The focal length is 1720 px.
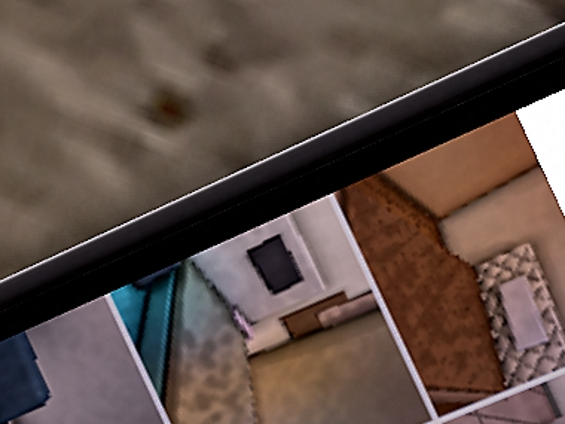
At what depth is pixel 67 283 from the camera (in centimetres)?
16.5

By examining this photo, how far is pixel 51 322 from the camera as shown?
6.54 inches

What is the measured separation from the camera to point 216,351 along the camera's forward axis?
0.536 ft

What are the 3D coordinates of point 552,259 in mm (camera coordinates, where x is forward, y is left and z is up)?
(156, -24, -4)

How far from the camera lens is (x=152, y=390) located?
0.165 meters

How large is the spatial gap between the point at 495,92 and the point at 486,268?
0.016 m

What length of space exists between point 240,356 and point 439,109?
3.0 cm

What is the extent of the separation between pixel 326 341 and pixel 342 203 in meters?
0.013

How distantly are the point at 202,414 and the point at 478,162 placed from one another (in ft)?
0.117

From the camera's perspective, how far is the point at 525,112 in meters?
0.154

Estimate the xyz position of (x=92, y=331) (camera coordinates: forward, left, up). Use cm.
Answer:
(16.5, 1.8, -1.1)

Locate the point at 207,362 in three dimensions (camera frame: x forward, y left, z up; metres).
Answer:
(0.164, 0.007, -0.014)

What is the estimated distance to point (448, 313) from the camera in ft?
0.519

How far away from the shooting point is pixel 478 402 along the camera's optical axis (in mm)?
159

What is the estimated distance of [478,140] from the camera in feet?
0.509

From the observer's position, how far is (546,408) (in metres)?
0.158
